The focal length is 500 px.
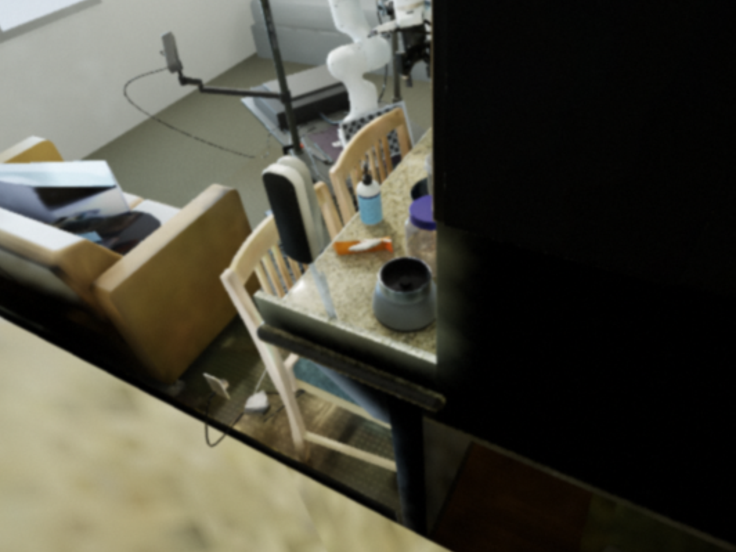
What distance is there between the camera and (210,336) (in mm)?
2345

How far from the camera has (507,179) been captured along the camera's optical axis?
62.7 cm

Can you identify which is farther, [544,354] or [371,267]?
[371,267]

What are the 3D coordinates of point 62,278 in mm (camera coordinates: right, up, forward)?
(-1046, -11, 1748)

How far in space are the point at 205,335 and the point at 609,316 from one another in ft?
6.43

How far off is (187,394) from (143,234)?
75.8 cm

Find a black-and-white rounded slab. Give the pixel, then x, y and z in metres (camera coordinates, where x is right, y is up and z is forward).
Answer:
(288, 180), at (-0.132, 0.158, 0.840)

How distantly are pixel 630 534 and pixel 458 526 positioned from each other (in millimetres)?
753

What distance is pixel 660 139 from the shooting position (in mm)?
506

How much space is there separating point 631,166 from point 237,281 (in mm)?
1001

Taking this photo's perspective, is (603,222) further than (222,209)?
No

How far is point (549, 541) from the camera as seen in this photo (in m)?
1.69

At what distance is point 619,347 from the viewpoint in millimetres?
718

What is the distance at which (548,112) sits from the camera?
0.55 meters

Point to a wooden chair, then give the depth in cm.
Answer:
(244, 267), 133.6 cm

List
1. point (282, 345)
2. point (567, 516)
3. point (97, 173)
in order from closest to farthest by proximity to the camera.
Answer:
point (282, 345) < point (567, 516) < point (97, 173)

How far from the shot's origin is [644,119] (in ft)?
1.65

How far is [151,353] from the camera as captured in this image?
204.6 centimetres

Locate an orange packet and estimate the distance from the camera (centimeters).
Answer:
[343, 249], 138.4 centimeters

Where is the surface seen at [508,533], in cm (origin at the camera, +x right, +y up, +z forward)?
(49.6, -90.9, 172.4)

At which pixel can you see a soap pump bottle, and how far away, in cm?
(374,215), 145.3 cm
